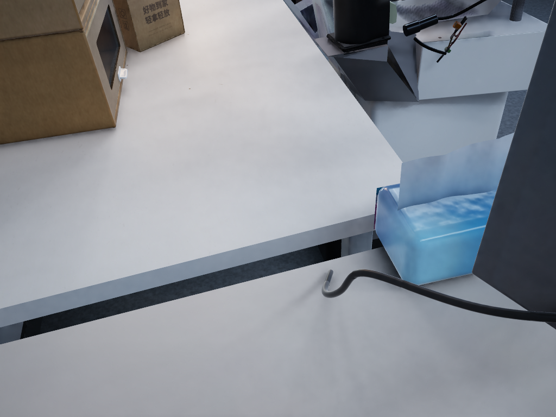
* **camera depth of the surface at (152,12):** 904 millimeters
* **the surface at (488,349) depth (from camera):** 390 millimeters
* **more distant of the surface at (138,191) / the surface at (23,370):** the surface at (138,191)
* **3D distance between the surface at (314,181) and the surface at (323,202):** 41 millimeters
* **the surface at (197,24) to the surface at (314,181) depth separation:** 437 millimeters
